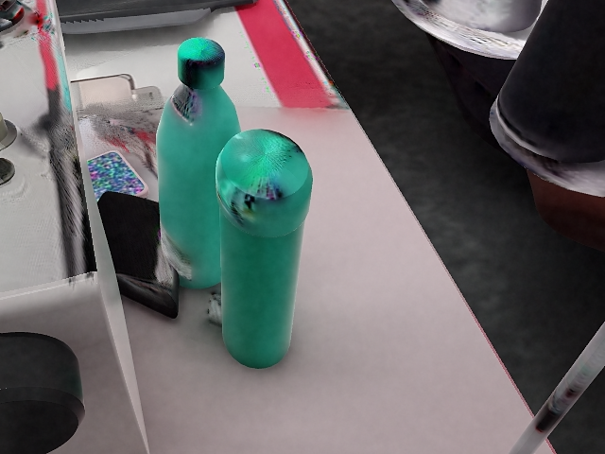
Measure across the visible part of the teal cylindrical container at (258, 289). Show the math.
Real size ≈ 5.8 cm
Opposite edges: (221, 285), (295, 294)
Apparent size = √((295 − 221)² + (294 − 285)²) = 75 px
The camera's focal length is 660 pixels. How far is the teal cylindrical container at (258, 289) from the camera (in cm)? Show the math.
Distance from the camera = focal length × real size ÷ apparent size = 660 × 5.8 ÷ 75 = 51.0 cm
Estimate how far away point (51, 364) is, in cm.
32.9
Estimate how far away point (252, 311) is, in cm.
49.7
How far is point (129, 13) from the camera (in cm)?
88.5
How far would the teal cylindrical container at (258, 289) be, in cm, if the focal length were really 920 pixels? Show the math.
Distance from the camera = focal length × real size ÷ apparent size = 920 × 5.8 ÷ 75 = 71.1 cm
